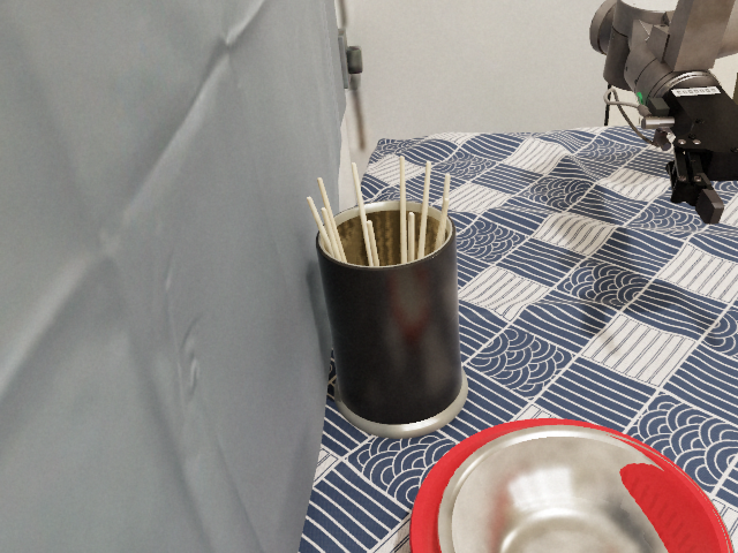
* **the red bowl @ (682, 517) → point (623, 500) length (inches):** 1.7
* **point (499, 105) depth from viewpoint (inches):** 51.2
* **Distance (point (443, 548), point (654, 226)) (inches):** 21.0
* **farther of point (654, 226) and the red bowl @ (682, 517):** point (654, 226)
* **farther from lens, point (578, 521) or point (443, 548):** point (578, 521)
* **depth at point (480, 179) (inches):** 37.5
